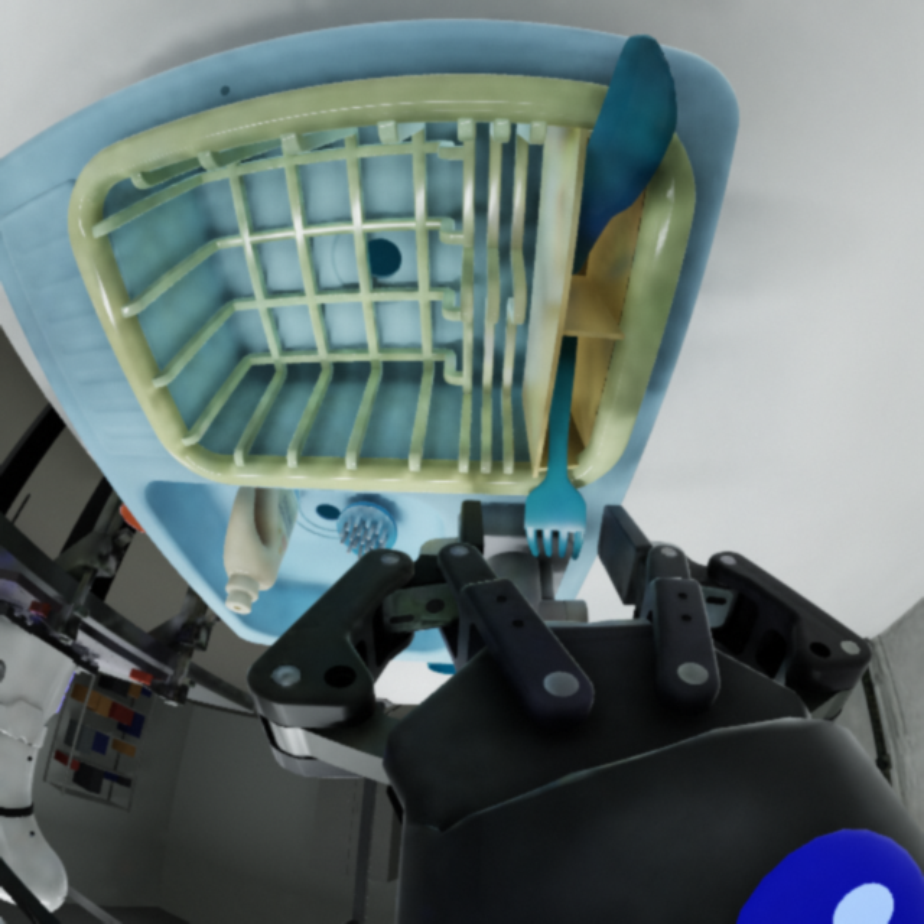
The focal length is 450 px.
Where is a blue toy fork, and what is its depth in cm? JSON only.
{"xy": [559, 510], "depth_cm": 16.8}
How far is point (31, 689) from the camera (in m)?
0.327
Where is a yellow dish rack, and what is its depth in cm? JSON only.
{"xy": [608, 371], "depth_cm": 13.9}
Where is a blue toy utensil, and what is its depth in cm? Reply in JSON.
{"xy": [622, 173], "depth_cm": 8.8}
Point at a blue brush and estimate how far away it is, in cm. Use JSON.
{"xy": [363, 524], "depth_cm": 27.9}
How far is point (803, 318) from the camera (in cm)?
21.3
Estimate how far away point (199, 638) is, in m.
0.488
